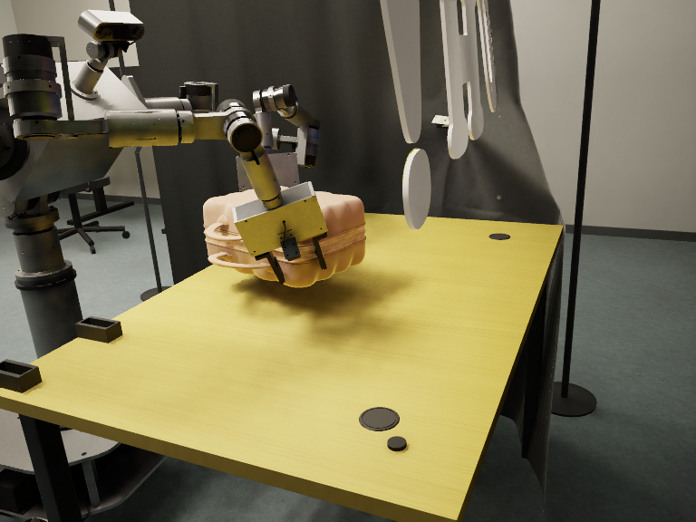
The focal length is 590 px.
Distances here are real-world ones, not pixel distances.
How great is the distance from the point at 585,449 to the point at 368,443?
1.369m

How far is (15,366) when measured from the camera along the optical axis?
3.168ft

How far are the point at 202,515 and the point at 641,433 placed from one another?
1402mm

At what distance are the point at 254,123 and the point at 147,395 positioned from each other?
17.49 inches

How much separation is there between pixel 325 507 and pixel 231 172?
52.08 inches

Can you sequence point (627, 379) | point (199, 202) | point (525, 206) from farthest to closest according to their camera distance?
point (199, 202)
point (627, 379)
point (525, 206)

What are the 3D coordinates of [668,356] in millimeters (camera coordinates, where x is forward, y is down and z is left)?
(2382, 385, -1291)

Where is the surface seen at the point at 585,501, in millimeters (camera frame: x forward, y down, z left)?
(1656, 674, -667)

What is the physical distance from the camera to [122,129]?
82.9 cm

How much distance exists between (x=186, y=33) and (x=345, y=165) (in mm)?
773

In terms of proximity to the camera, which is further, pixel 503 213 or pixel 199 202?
pixel 199 202

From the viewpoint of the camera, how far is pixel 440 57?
192.5 cm

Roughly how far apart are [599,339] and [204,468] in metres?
1.711

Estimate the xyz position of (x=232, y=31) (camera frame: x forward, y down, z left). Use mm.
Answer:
(2121, -824, 415)

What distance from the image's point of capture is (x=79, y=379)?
962mm

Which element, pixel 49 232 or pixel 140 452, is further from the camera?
pixel 140 452

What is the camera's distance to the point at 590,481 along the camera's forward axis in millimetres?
1730

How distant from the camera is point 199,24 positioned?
7.185ft

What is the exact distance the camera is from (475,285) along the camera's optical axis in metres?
1.251

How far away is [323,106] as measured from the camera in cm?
212.1

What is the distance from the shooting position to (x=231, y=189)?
7.876 feet

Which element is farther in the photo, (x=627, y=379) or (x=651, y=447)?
(x=627, y=379)

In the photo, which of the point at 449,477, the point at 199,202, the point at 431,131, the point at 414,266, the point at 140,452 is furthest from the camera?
the point at 199,202
